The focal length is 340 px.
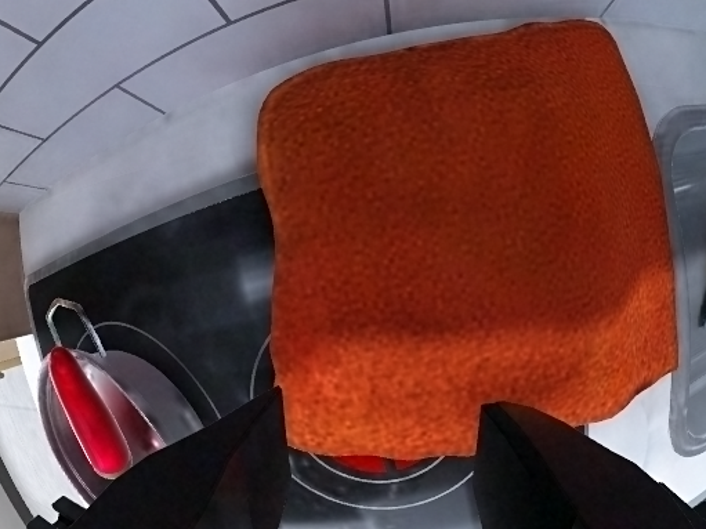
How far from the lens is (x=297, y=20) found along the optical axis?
9.0cm

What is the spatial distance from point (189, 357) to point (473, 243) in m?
0.11

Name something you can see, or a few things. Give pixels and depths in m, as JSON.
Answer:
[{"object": "orange towel", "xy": [481, 159], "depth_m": 0.090}, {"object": "red chili pepper", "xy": [96, 438], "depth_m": 0.097}]

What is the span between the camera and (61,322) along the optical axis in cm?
13.0

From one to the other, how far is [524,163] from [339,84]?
6.5cm

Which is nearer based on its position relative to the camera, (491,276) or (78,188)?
(491,276)

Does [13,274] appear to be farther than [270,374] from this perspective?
Yes

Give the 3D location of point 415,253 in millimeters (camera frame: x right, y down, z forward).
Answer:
(17, -3, 94)

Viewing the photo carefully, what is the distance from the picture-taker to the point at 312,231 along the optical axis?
0.10 m

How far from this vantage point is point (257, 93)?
0.381 feet

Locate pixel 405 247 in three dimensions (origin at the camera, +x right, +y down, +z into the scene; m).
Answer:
(0.015, -0.005, 0.094)

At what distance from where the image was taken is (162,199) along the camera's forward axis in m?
0.12

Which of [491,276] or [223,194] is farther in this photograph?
[223,194]

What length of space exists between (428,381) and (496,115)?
8.4 cm

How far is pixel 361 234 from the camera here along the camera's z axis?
9.6 cm

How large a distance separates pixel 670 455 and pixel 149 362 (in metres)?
0.25

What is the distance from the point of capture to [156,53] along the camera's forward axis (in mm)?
84

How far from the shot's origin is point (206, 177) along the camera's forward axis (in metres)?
0.12
